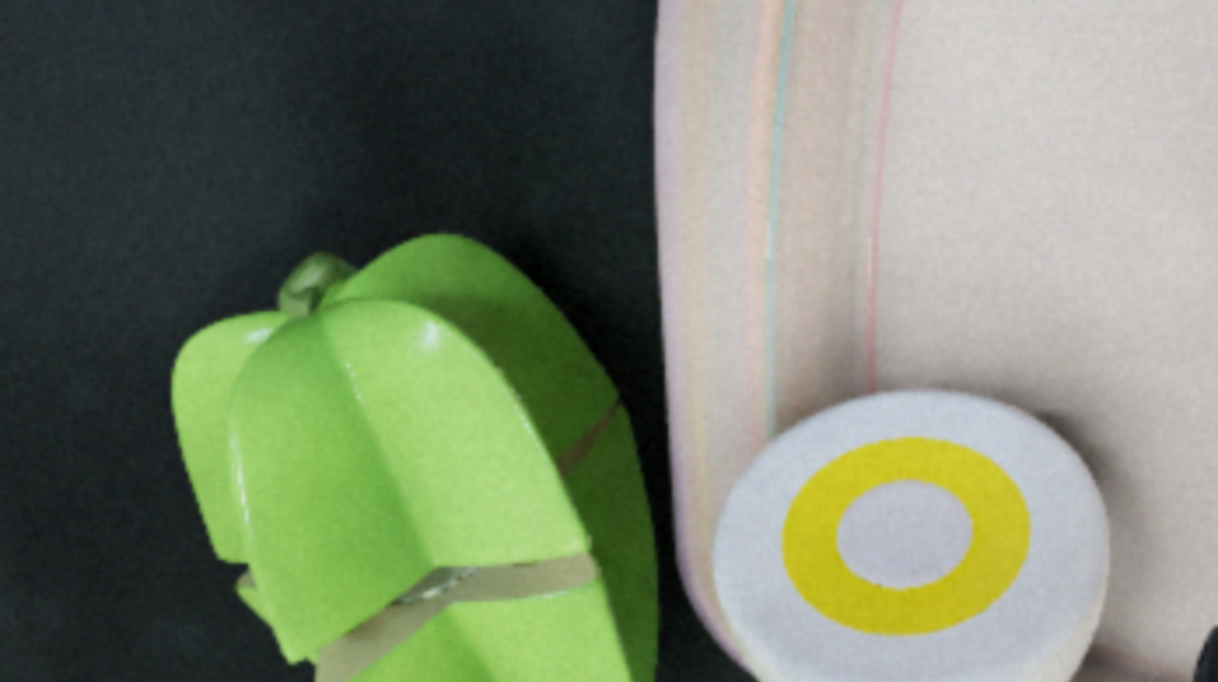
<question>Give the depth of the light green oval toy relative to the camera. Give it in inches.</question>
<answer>6 inches</answer>
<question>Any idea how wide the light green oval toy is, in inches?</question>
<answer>2 inches</answer>
